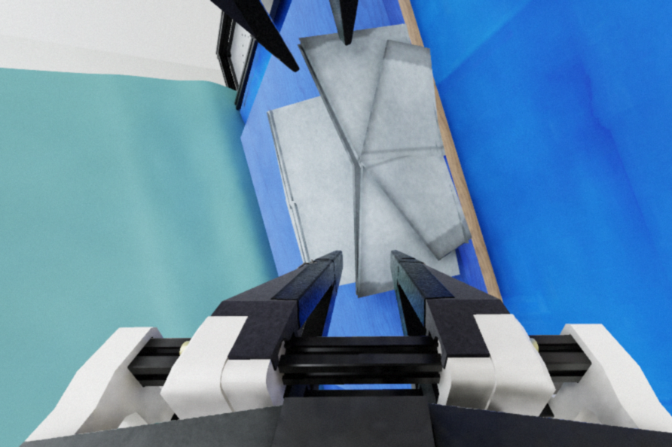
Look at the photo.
Closer to the jaws, point [521, 44] or is it point [508, 191]?

Point [508, 191] is nearer.

From the jaws, how far left or right is point [647, 3] (cm)?

From here, 16 cm right.

How far should the end effector advance along its axis to be level with point [647, 3] (cm)?

Around 7 cm forward.

